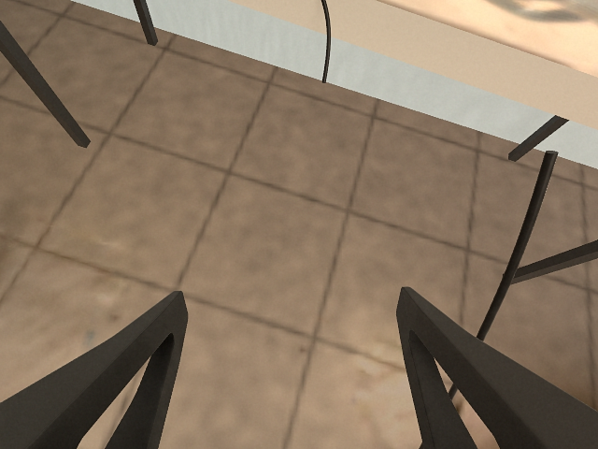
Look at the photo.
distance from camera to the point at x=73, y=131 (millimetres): 989
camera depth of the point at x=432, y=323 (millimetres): 94
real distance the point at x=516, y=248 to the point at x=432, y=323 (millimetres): 236
